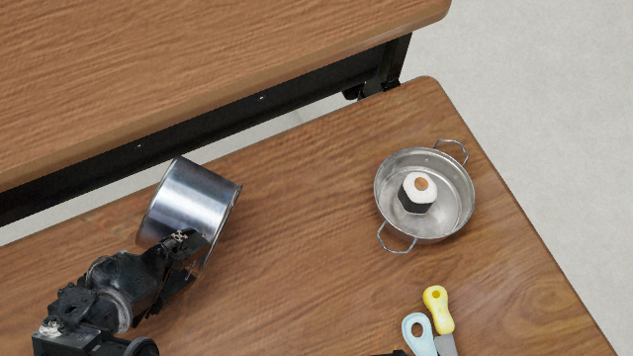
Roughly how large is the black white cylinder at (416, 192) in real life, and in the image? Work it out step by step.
Actual size ≈ 4.2 cm
Edge pixels: (405, 211), (428, 176)
Apparent size = √((428 − 405)² + (211 − 176)²) = 42 px
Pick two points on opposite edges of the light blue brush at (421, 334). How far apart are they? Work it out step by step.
Actual size ≈ 2.8 cm
Edge pixels: (404, 339), (432, 332)
Apparent size = √((432 − 404)² + (339 − 332)²) = 29 px
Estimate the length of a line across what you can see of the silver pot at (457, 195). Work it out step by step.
Actual size ≈ 10.1 cm
Edge pixels: (375, 205), (473, 186)
Apparent size = √((473 − 375)² + (205 − 186)²) = 100 px
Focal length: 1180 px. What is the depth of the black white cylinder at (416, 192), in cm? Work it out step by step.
Distance = focal length × actual size ÷ apparent size = 1180 × 4.2 ÷ 42 = 118.0 cm
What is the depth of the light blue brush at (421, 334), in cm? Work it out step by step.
Distance = focal length × actual size ÷ apparent size = 1180 × 2.8 ÷ 29 = 113.9 cm
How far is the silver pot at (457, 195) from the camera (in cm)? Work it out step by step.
Distance = focal length × actual size ÷ apparent size = 1180 × 10.1 ÷ 100 = 119.2 cm
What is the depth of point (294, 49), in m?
1.101
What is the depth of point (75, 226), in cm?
113.0
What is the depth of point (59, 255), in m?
1.114
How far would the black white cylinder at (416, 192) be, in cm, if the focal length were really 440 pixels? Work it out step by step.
Distance = focal length × actual size ÷ apparent size = 440 × 4.2 ÷ 42 = 44.0 cm
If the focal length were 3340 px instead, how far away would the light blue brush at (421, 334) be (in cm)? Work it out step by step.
Distance = focal length × actual size ÷ apparent size = 3340 × 2.8 ÷ 29 = 322.5 cm
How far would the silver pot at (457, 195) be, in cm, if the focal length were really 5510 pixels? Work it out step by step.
Distance = focal length × actual size ÷ apparent size = 5510 × 10.1 ÷ 100 = 556.5 cm
